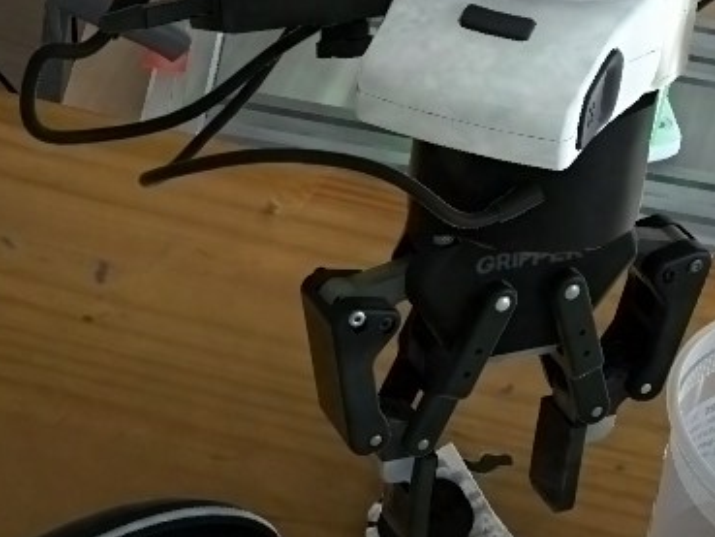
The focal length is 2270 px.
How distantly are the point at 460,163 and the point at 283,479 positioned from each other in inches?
7.95

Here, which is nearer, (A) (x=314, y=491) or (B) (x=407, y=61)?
(B) (x=407, y=61)

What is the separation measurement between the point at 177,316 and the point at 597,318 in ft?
0.582

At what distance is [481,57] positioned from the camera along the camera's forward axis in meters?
0.624

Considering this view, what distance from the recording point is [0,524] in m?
0.807

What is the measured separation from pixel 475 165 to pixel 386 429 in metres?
0.099

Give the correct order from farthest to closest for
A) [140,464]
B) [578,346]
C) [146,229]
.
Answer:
[146,229]
[140,464]
[578,346]

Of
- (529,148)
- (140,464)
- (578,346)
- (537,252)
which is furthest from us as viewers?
(140,464)

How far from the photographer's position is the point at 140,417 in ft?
2.819

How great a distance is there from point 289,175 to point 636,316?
10.07 inches

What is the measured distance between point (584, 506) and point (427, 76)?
28.8 centimetres

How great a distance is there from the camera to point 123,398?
34.08 inches

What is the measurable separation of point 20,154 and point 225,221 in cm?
9.4

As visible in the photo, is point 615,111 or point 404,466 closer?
point 615,111

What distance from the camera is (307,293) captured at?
71.6 centimetres

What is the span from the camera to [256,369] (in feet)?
2.921

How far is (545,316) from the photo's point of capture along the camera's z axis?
2.425 feet

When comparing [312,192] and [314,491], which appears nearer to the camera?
[314,491]

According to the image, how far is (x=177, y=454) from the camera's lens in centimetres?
84.7

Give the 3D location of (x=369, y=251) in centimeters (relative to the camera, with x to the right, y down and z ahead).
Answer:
(0.5, -0.7, 95.8)

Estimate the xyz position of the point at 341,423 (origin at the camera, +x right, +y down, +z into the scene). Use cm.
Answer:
(-0.5, 5.0, 73.0)

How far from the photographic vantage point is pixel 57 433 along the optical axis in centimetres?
84.6

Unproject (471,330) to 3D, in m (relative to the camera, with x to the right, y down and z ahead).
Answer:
(0.036, 0.020, 0.722)
